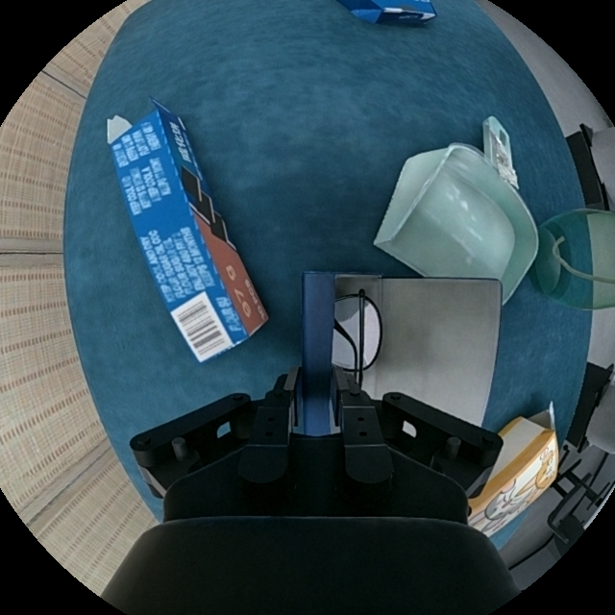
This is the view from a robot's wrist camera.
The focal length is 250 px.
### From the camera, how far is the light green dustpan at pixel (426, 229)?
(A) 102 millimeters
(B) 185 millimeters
B

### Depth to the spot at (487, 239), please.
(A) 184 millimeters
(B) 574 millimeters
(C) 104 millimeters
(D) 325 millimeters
A

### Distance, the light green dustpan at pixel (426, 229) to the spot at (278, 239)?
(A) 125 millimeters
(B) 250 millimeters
A

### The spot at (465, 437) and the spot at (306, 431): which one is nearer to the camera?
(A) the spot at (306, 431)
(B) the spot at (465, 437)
B

